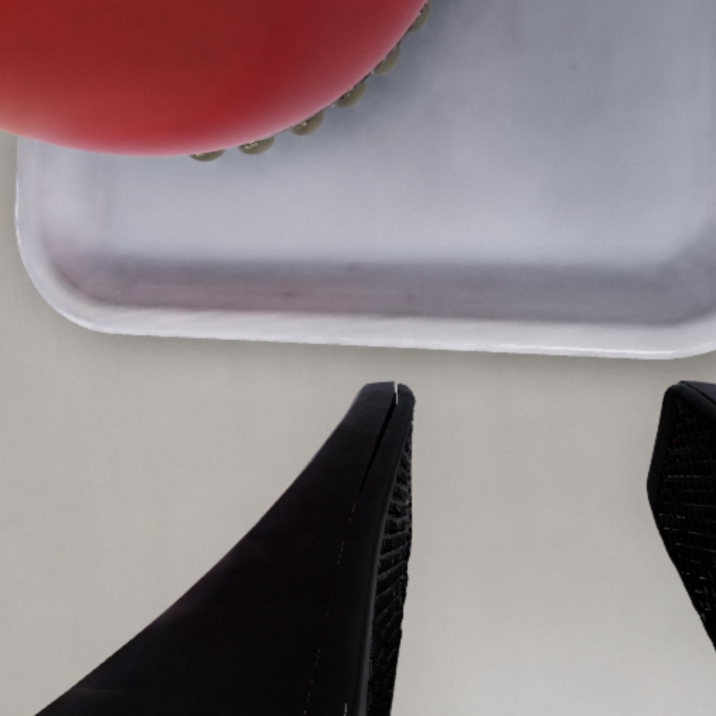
The distance from the fingertips to the point at (614, 654) is 8.2 cm.
